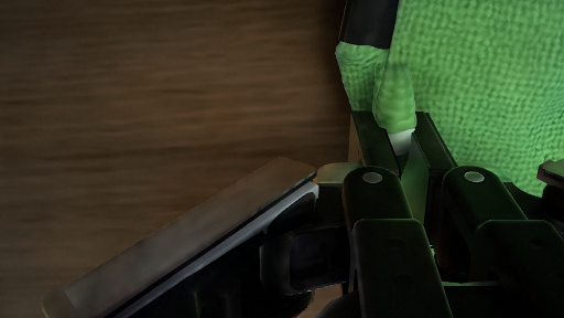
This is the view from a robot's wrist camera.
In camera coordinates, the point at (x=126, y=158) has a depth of 18.3 cm.
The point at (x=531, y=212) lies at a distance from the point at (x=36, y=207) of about 14.4 cm.
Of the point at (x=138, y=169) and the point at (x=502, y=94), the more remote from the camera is the point at (x=138, y=169).
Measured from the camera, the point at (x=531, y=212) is 12.3 cm away.
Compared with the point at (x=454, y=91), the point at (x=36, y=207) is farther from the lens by 2.9 cm.
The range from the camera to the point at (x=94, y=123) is 17.8 cm.
